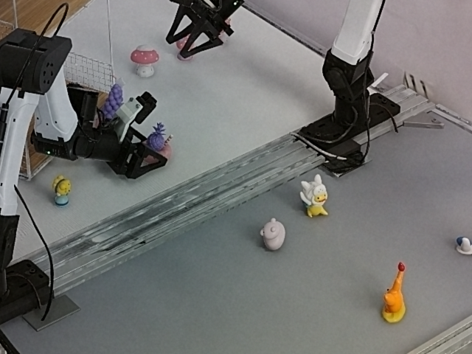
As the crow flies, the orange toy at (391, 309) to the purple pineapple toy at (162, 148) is 0.6 meters.
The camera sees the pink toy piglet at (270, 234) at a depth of 2.5 meters.
